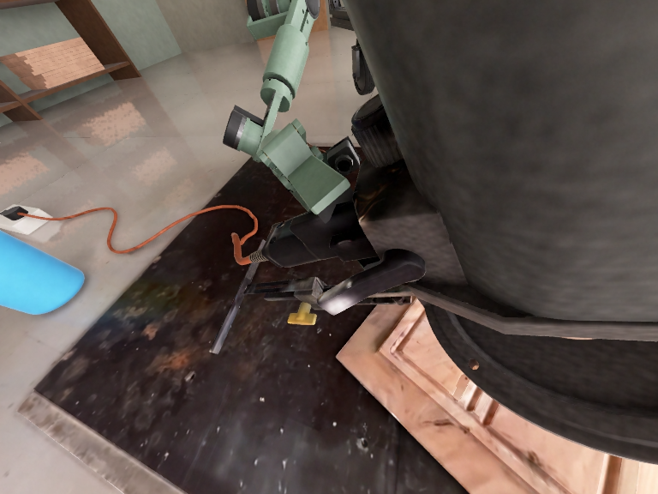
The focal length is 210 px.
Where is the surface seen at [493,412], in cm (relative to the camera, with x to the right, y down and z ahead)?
(17.7, 17.8, 23.0)

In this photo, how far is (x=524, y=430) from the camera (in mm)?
217

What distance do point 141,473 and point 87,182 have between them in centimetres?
107.7

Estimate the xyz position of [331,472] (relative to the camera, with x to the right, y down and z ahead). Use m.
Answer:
(0.003, 0.247, 0.235)

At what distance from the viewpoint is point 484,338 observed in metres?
0.140

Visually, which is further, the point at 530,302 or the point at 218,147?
the point at 218,147

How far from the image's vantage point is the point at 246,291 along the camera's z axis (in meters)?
0.275

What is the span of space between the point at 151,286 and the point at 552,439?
63.4 cm

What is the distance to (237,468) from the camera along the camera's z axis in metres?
0.248

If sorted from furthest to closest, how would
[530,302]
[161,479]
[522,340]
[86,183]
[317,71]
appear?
[317,71], [86,183], [161,479], [522,340], [530,302]

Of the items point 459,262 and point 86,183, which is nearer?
point 459,262

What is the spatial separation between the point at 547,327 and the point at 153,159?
3.946 feet

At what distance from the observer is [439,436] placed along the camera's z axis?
23.0 centimetres

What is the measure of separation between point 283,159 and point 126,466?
42.0cm

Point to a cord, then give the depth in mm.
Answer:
[236, 239], 265 mm

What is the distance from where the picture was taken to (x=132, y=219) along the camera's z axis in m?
0.637

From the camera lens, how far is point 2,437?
1.077 ft

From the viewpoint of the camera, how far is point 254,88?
4.338 feet
